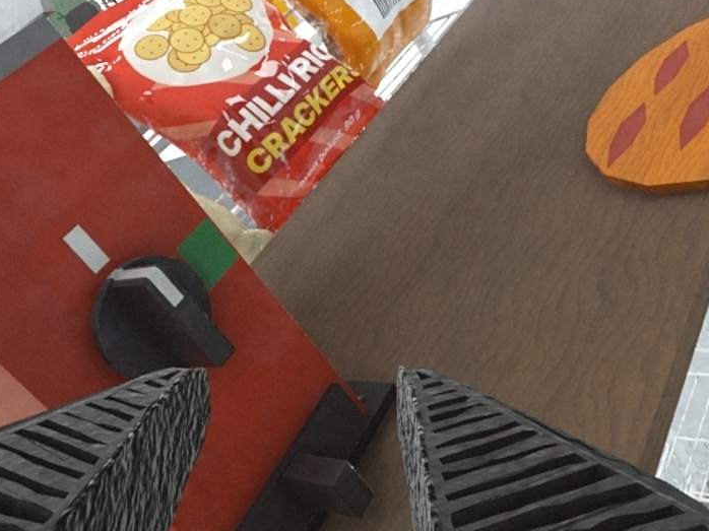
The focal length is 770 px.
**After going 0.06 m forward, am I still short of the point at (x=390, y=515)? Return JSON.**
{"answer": true}

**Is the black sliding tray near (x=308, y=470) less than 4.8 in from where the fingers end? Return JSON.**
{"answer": false}

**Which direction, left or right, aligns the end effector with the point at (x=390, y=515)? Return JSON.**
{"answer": "right"}

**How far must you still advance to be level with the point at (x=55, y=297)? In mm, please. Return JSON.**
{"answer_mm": 102}

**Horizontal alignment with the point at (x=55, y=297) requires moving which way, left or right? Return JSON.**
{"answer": "left"}

